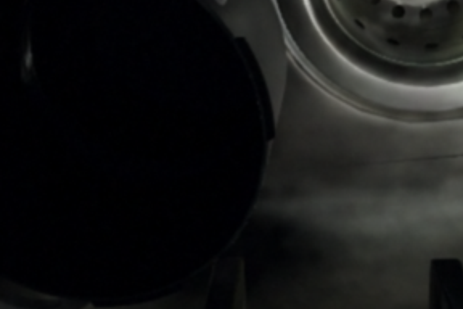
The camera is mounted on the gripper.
Question: Specify the displacement of the fingertips to pixel (74, 7), resolved along the gripper's left-right, up-down and forward-back axes.
A. 9.5 cm to the right, 3.9 cm up, 12.3 cm forward
B. 9.5 cm to the right, 3.9 cm down, 12.3 cm forward
C. 9.5 cm to the left, 3.9 cm up, 12.3 cm forward
D. 9.5 cm to the left, 3.9 cm down, 12.3 cm forward
Answer: C.

Question: Would moving the gripper 8.3 cm in its pointing direction leave it still before the pot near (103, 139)?
A. No
B. Yes
Answer: B.

Question: Please report the left/right offset of the pot from the gripper.
A. 8.9 cm to the right
B. 8.9 cm to the left
Answer: B.

